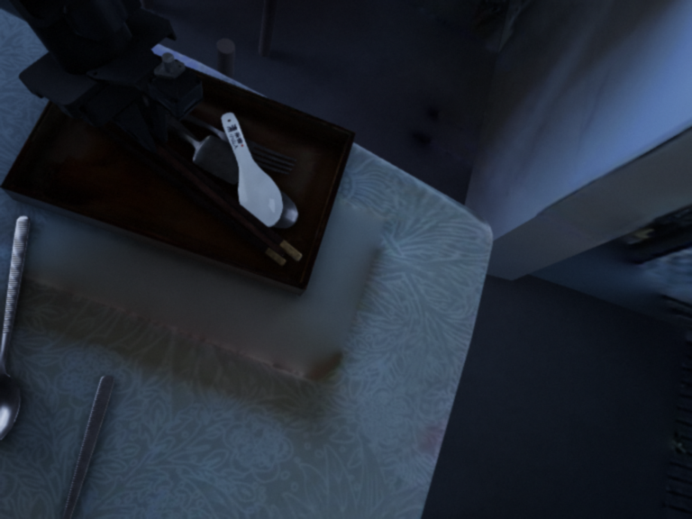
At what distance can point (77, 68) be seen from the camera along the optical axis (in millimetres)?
358

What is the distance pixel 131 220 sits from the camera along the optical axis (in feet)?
1.594

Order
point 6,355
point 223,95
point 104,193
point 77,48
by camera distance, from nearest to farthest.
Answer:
point 77,48 → point 6,355 → point 104,193 → point 223,95

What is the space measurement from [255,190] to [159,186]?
93 millimetres

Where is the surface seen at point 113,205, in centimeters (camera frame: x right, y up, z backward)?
(-22.2, 5.1, -48.5)

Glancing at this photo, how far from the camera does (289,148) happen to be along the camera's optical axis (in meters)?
0.545

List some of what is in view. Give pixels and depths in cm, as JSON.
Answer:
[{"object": "brown chopstick", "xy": [211, 193], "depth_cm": 46.0}, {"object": "white ceramic spoon", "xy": [250, 175], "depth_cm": 51.2}, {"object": "silver spoon", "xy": [15, 274], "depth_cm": 45.0}]

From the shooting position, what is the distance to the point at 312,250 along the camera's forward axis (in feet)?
1.621

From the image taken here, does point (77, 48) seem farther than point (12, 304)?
No

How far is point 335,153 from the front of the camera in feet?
1.824

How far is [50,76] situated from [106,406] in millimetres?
270

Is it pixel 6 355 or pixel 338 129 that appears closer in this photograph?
pixel 6 355

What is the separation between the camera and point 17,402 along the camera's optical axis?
0.420m

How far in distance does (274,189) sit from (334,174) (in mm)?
76

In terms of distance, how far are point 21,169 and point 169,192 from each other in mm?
126

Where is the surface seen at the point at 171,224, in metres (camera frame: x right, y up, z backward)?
(-0.169, 0.034, -0.494)

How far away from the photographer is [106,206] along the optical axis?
48.4 centimetres

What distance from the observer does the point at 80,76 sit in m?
0.363
